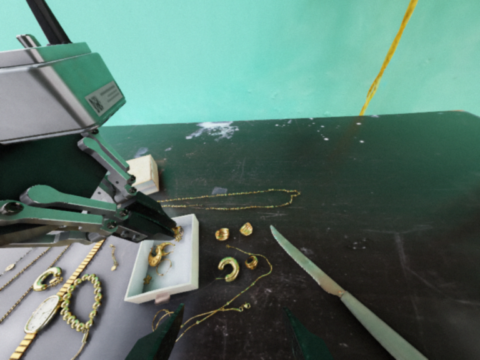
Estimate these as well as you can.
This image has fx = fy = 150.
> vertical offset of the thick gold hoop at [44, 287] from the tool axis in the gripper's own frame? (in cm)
2.0 cm down
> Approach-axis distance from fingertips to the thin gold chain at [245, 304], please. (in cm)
3.6 cm
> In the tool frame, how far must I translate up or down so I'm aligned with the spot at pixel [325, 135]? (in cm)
23.1 cm up
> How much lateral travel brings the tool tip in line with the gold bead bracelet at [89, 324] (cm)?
14.3 cm left
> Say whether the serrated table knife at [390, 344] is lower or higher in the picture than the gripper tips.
lower
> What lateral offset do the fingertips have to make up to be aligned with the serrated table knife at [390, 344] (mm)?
131 mm right
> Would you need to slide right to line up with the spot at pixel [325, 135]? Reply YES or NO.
YES
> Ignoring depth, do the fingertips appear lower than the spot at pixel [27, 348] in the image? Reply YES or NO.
NO
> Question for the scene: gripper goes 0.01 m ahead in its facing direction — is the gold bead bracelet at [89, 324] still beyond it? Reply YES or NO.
YES
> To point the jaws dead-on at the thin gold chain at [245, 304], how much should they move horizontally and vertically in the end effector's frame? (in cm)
1.1 cm right / 2.6 cm down
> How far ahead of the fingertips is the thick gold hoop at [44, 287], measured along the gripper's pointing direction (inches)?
2.2 in
